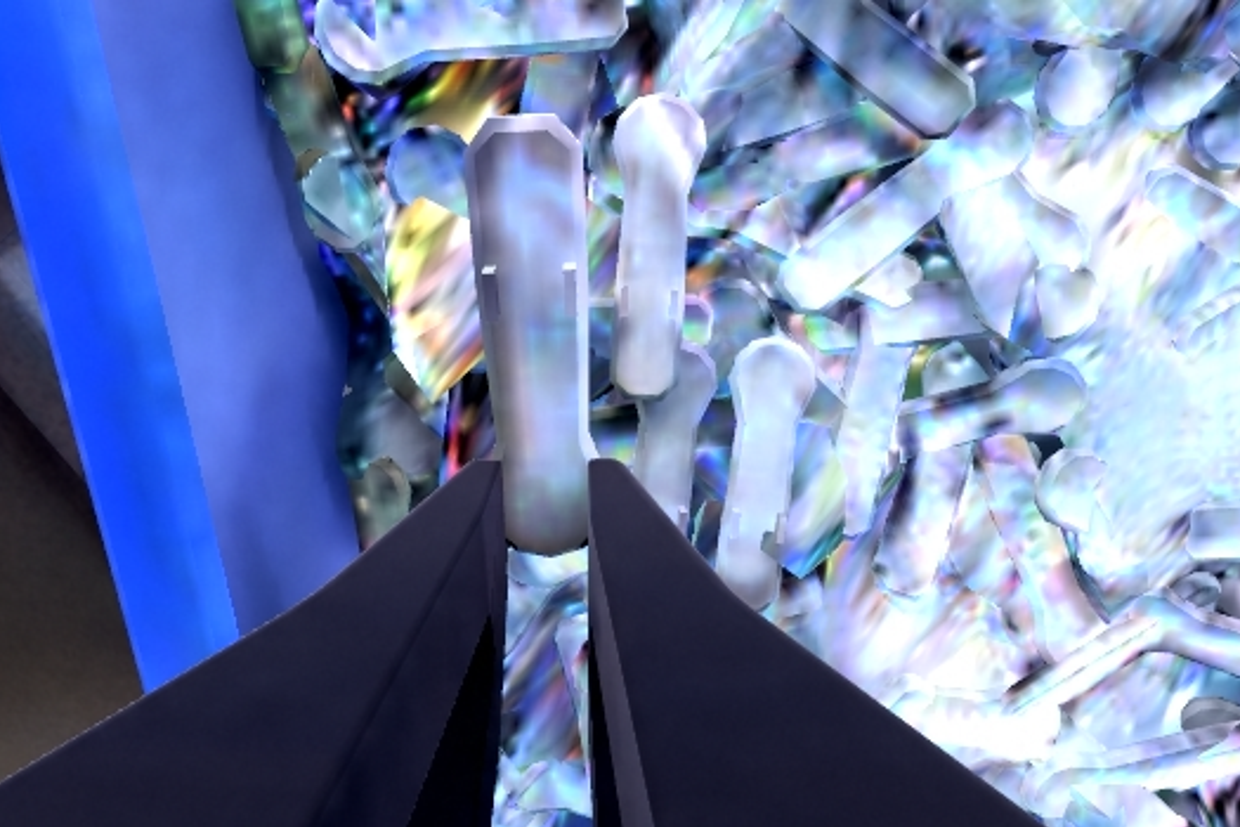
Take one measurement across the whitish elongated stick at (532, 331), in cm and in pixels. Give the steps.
Physical span ≈ 4.0 cm
Edge pixels: (521, 116), (544, 557)
Span in pixels = sqrt((544 - 521)^2 + (557 - 116)^2) = 442 px
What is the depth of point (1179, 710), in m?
0.15
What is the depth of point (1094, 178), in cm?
13.2
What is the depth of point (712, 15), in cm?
12.3
